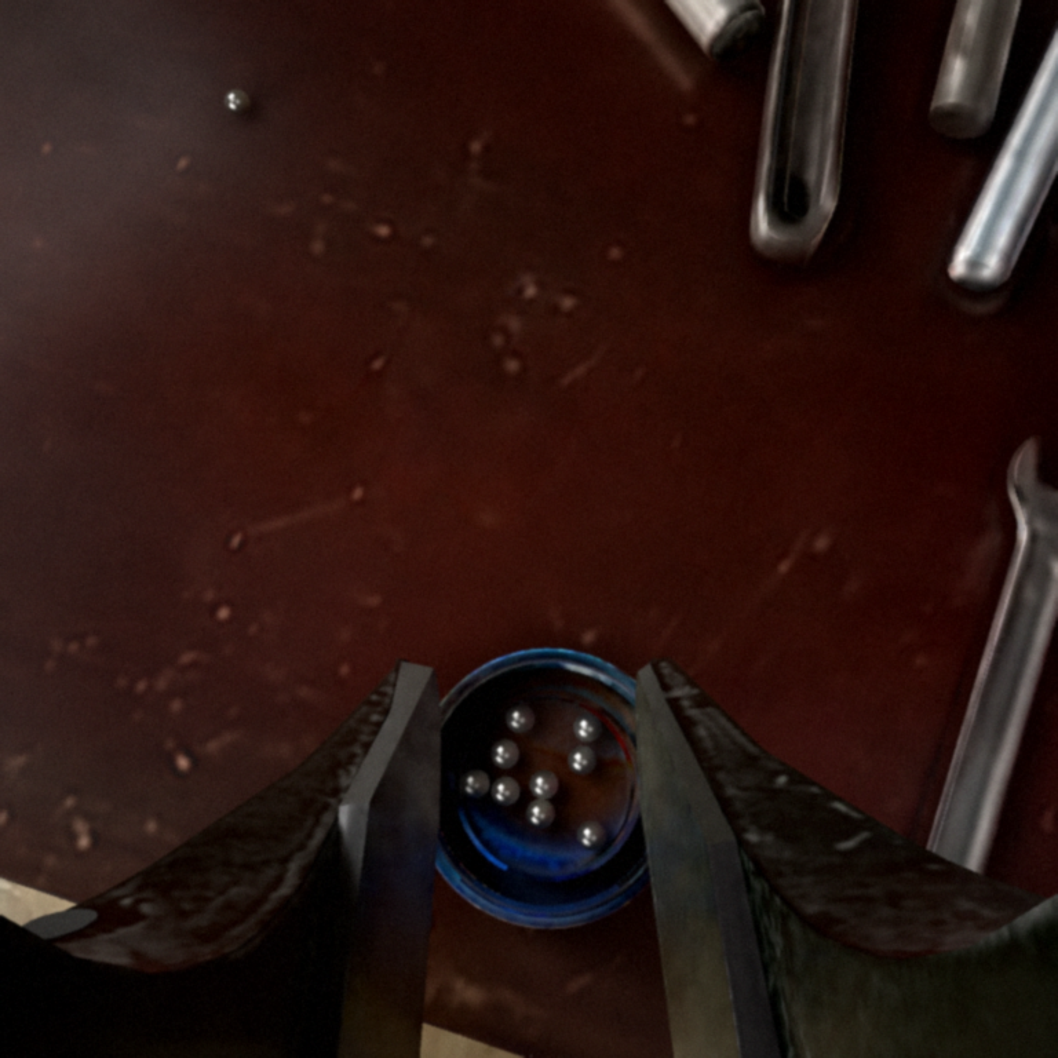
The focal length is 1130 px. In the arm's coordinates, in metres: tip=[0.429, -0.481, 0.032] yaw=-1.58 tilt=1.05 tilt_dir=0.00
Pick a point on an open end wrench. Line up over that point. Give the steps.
Open end wrench: at (1015, 659)
Going straight down, the gripper lands at: (533, 681)
Offset right in the picture ≈ 0.081 m
Offset up in the picture ≈ 0.002 m
Picture right, in the arm's axes = (cos(yaw), sin(yaw)) = (cos(-1.58), sin(-1.58)) = (-0.009, -1.000)
Picture up, in the arm's axes = (-sin(yaw), cos(yaw)) = (1.000, -0.009)
Move = offset right × picture right + offset up × picture up = 0.081 × (-0.009, -1.000) + 0.002 × (1.000, -0.009) = (0.001, -0.081) m
Target = tip + move = (0.429, -0.481) + (0.001, -0.081) = (0.430, -0.562) m
Length of the move = √(0.001² + (-0.081)²) = 0.081 m
Already lined up (within 0.02 m)? 0.081 ≥ 0.02, so no
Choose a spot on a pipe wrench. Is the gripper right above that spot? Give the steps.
Pipe wrench: at (792, 88)
Going straight down, the gripper lands at: (533, 681)
Offset right in the picture ≈ 0.049 m
Offset up in the picture ≈ 0.103 m
Picture right, in the arm's axes = (cos(yaw), sin(yaw)) = (cos(-1.58), sin(-1.58)) = (-0.009, -1.000)
Picture up, in the arm's axes = (-sin(yaw), cos(yaw)) = (1.000, -0.009)
Move = offset right × picture right + offset up × picture up = 0.049 × (-0.009, -1.000) + 0.103 × (1.000, -0.009) = (0.103, -0.050) m
Target = tip + move = (0.429, -0.481) + (0.103, -0.050) = (0.532, -0.531) m
Length of the move = √(0.103² + (-0.050)²) = 0.114 m
Lined up (within 0.02 m)? 0.114 ≥ 0.02, so no
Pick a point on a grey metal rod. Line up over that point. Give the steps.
Grey metal rod: at (978, 97)
Going straight down, the gripper lands at: (533, 681)
Offset right in the picture ≈ 0.082 m
Offset up in the picture ≈ 0.102 m
Picture right, in the arm's axes = (cos(yaw), sin(yaw)) = (cos(-1.58), sin(-1.58)) = (-0.009, -1.000)
Picture up, in the arm's axes = (-sin(yaw), cos(yaw)) = (1.000, -0.009)
Move = offset right × picture right + offset up × picture up = 0.082 × (-0.009, -1.000) + 0.102 × (1.000, -0.009) = (0.101, -0.083) m
Target = tip + move = (0.429, -0.481) + (0.101, -0.083) = (0.530, -0.564) m
Length of the move = √(0.101² + (-0.083)²) = 0.131 m
Already lined up (within 0.02 m)? 0.131 ≥ 0.02, so no
